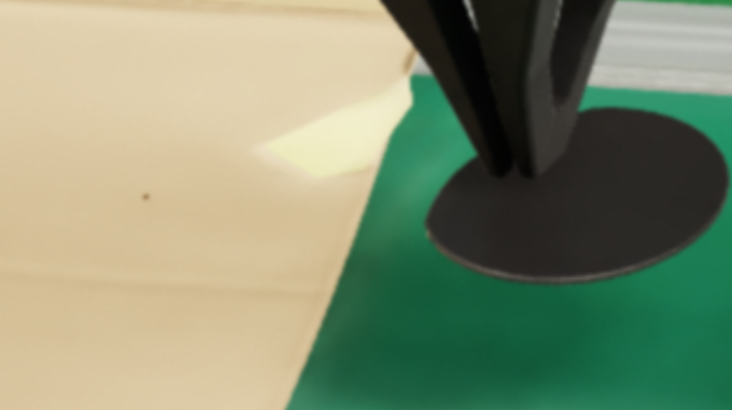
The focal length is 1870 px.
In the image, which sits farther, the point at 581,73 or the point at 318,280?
the point at 318,280

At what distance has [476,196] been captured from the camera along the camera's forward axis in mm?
392

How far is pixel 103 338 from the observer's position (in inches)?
16.67

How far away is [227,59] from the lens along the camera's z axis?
1.661ft

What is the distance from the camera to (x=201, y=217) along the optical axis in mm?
457

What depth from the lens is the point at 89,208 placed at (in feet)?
1.524

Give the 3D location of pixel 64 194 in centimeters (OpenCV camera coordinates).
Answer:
(-7.6, -0.3, 47.0)

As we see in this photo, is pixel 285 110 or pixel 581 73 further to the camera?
pixel 285 110

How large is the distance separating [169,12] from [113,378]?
0.482ft

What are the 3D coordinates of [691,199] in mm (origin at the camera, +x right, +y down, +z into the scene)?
(67, -1, 386)

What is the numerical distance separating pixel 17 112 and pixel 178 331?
105mm

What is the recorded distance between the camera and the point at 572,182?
39.6cm

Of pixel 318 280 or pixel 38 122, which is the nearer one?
pixel 318 280

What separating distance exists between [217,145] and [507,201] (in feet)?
0.368

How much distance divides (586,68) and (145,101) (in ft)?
0.484

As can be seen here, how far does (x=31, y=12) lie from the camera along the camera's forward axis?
0.533 meters

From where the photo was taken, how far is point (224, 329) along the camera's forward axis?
0.423 meters
